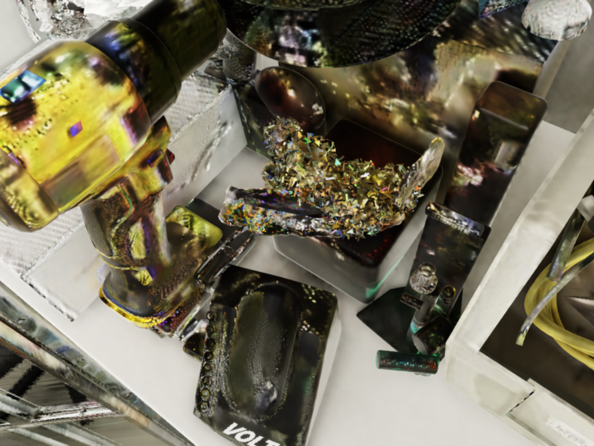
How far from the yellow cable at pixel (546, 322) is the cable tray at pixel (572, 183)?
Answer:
10.5 cm.
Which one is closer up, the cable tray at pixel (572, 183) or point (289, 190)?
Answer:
The cable tray at pixel (572, 183).
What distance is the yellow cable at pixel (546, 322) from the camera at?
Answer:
31.1 cm.
